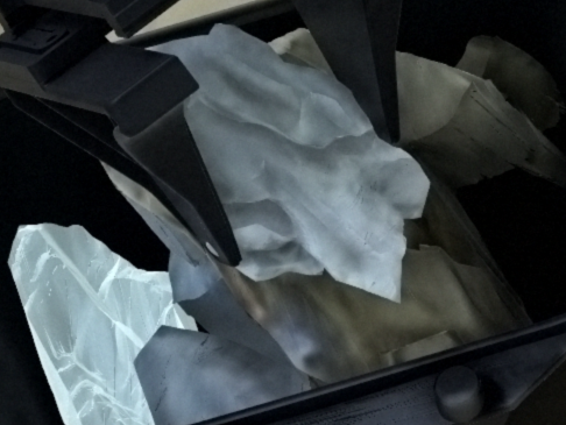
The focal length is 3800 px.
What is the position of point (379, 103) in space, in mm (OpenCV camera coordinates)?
(25, -28, 987)

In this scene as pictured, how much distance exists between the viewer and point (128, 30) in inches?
34.96

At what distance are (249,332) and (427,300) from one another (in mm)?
77

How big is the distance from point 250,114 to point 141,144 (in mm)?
76

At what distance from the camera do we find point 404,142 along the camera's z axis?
103.2 centimetres

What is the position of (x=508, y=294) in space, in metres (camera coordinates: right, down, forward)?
(0.062, 0.022, 1.045)

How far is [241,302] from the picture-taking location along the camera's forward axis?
3.386 feet

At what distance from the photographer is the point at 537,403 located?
100.9 centimetres

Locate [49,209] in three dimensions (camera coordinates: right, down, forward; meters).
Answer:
(-0.067, -0.001, 1.089)

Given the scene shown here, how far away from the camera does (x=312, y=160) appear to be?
0.991 m

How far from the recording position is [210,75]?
0.994 metres

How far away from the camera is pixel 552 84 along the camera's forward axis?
107.2 cm

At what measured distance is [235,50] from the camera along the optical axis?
993 mm

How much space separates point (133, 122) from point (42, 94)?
56 mm

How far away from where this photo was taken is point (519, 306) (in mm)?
1048

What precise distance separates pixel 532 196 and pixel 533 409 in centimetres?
12.9
